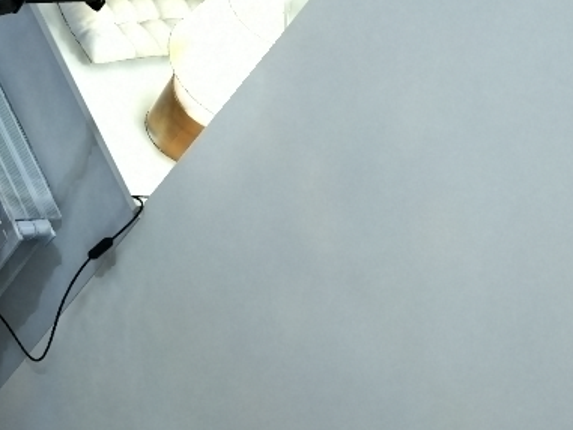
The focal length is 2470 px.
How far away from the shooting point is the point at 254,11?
440.4cm

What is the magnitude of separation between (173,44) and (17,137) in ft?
1.385

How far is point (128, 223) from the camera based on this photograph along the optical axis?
14.413 feet

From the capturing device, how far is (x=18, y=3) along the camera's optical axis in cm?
406.7

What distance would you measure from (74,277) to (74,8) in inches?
19.38

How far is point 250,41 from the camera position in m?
4.255

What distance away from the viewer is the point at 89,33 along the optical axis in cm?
450.7

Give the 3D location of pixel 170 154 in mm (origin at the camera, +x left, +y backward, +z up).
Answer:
(210, -4484, 110)

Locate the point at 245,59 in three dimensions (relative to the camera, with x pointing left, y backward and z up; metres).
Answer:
(0.070, -4.272, 0.269)

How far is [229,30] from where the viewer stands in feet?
13.992

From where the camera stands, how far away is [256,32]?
14.180 feet

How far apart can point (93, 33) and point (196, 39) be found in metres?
0.272

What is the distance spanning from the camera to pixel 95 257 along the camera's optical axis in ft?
14.624

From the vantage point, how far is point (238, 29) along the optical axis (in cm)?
425.5

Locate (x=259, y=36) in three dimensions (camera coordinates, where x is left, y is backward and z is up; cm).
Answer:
(4.6, -424.7, 30.6)
